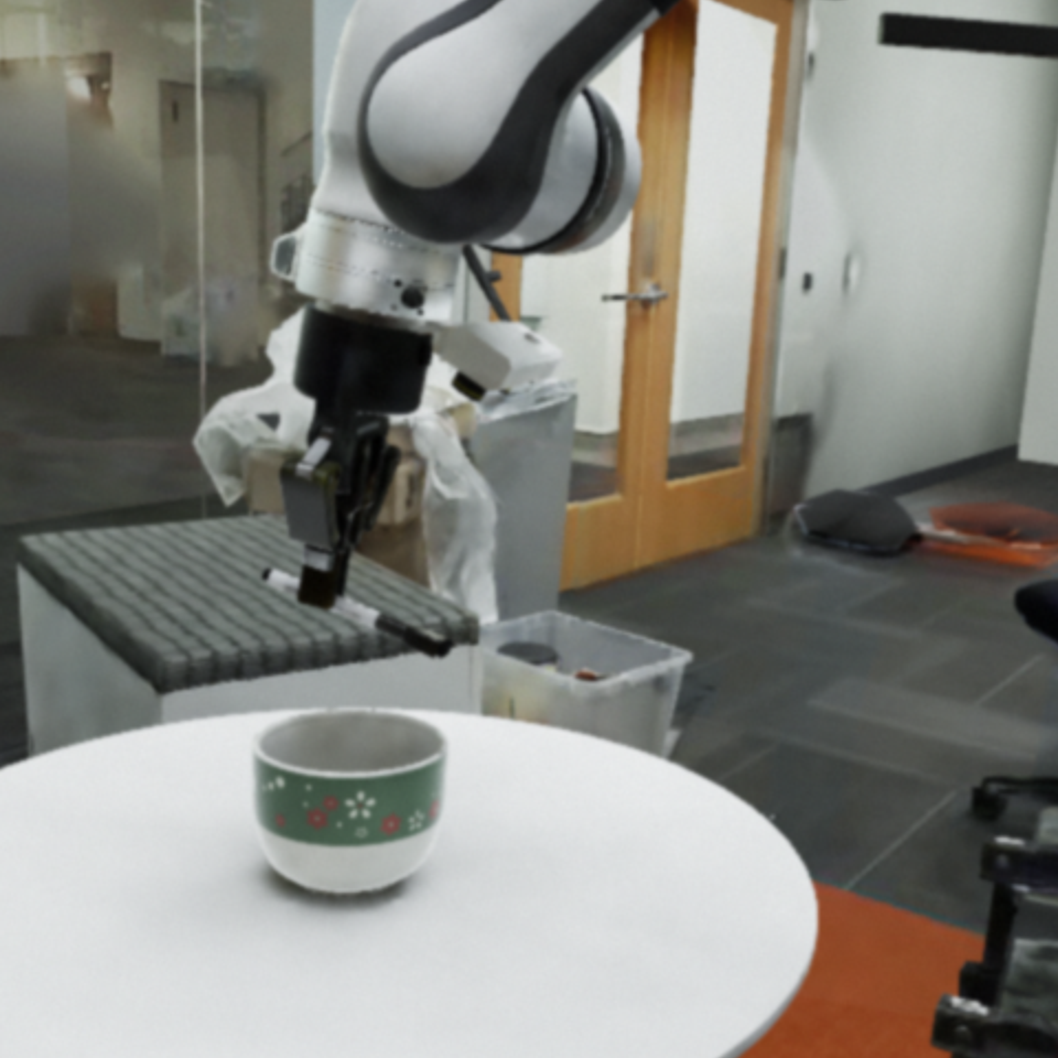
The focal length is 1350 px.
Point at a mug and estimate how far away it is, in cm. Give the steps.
Position in the image: (329, 790)
Edge pixels: (253, 803), (445, 803)
Size in pixels = 445 − 253 = 192 px
Actual size ≈ 11.4 cm
Depth = focal length × actual size / size in pixels = 1350 × 11.4 / 192 = 80.2 cm
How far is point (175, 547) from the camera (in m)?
2.27
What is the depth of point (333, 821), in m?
0.79
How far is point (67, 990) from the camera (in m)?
0.71
